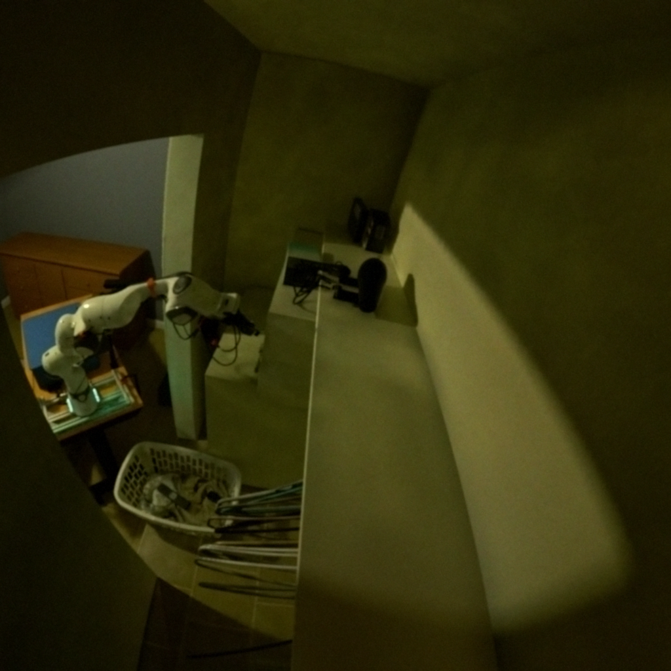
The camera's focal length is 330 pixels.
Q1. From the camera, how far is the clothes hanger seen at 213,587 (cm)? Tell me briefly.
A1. It's roughly 47.3 centimetres from the lens.

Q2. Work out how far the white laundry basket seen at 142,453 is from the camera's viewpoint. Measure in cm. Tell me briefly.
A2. It's roughly 144.5 centimetres from the lens.

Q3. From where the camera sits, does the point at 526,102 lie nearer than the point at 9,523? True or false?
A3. False

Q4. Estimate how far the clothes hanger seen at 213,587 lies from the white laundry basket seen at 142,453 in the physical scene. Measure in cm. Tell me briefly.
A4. Roughly 124.3 centimetres in a straight line.

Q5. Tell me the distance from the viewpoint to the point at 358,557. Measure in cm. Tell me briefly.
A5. I'd say 38.3 centimetres.

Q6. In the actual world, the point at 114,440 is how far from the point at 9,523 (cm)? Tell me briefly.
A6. About 204.5 centimetres.

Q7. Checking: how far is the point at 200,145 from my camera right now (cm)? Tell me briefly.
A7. It's 93.4 centimetres away.

